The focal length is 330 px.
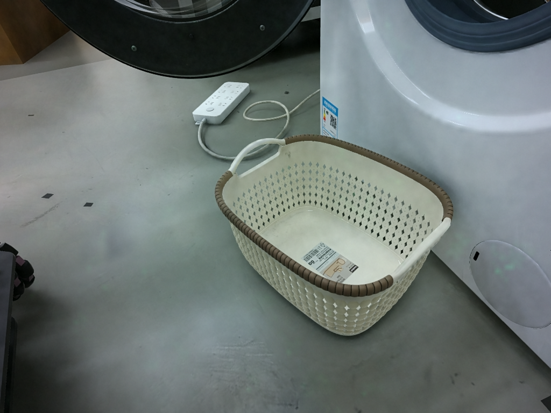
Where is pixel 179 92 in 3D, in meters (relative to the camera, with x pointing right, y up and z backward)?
(-0.329, 0.392, -1.142)

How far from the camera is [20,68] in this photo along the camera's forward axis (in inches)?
58.45

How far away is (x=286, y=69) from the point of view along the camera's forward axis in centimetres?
122.2

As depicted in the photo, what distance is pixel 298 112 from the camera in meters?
0.963

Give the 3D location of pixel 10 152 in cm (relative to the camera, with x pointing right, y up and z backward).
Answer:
(-73.1, 14.8, -91.9)

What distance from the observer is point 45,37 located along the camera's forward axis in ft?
5.634

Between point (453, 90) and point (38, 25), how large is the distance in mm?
2041

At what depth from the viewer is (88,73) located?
1357 mm

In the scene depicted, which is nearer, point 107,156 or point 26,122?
point 107,156

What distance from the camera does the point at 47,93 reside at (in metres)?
1.233

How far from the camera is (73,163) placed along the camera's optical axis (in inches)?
33.59

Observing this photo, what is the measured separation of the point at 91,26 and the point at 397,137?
493 millimetres

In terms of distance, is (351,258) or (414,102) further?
(351,258)

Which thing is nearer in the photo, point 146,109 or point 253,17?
point 253,17

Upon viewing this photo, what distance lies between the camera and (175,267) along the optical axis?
0.573 m

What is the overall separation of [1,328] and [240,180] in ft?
1.100

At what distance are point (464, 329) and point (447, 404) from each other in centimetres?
10.6
